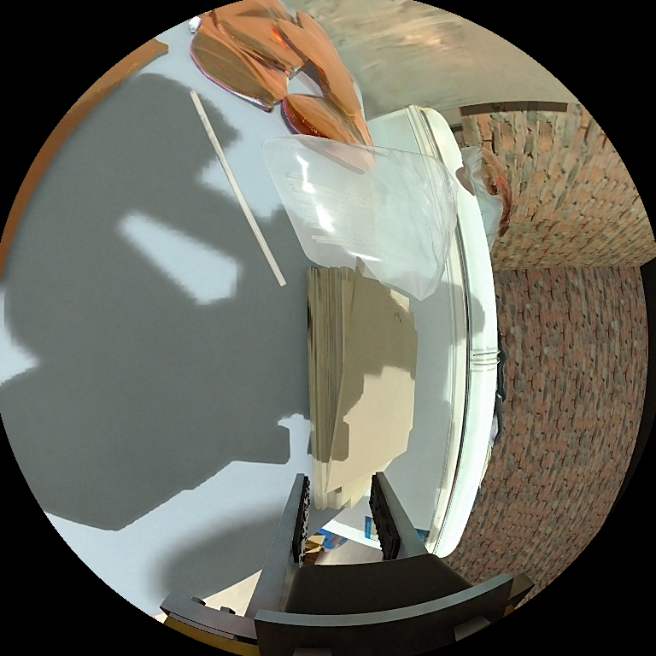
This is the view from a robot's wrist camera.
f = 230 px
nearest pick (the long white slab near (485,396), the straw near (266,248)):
straw
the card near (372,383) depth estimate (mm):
180
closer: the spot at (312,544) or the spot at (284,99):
spot at (284,99)
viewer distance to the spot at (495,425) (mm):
315
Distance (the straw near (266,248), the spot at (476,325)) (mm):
317
